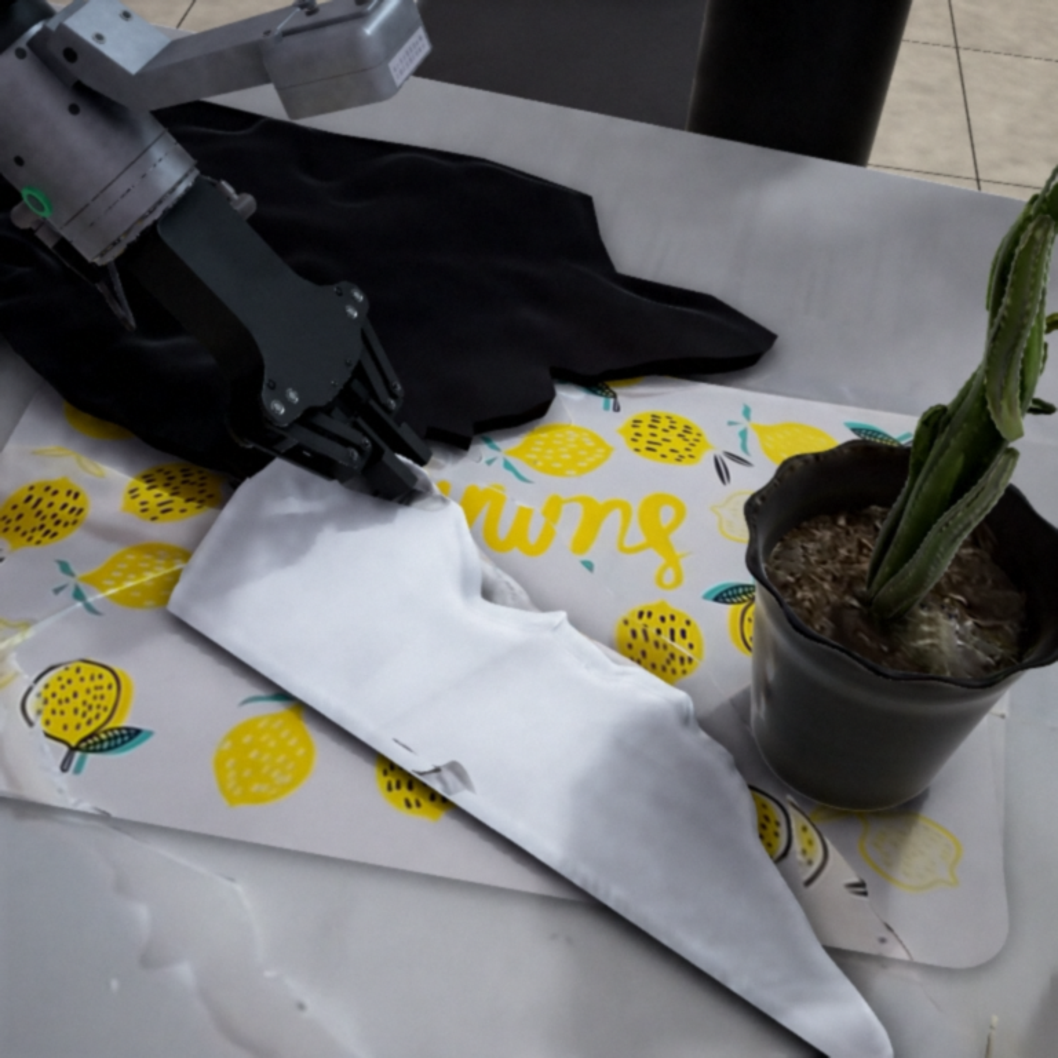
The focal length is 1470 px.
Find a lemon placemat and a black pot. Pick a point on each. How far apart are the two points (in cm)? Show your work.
Lemon placemat: pixel (999, 717), depth: about 59.8 cm
Black pot: pixel (831, 699), depth: about 50.7 cm
Difference across the image: about 8.9 cm
Depth difference = 59.8 - 50.7 = 9.1 cm
Straight-line distance = sqrt(difference across the image^2 + depth difference^2) = sqrt(8.9^2 + 9.1^2) = 12.7 cm
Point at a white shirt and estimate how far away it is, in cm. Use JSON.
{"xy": [638, 754], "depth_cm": 55.5}
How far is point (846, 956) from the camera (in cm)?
51.9
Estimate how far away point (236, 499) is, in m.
0.624
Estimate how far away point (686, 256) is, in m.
0.813
